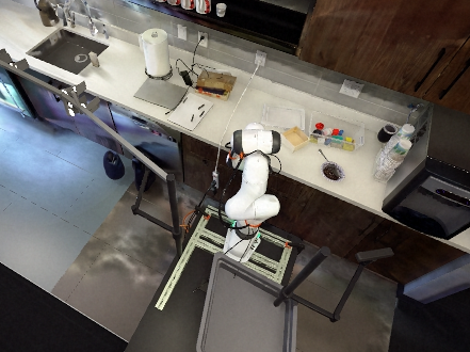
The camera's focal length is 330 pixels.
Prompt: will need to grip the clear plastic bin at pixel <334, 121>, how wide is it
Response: 0.2 m

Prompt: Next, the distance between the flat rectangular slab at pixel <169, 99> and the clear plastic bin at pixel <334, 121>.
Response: 1.1 m

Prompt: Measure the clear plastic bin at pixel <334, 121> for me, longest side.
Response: 0.3 m

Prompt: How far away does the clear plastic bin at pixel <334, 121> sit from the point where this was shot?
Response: 2.2 m

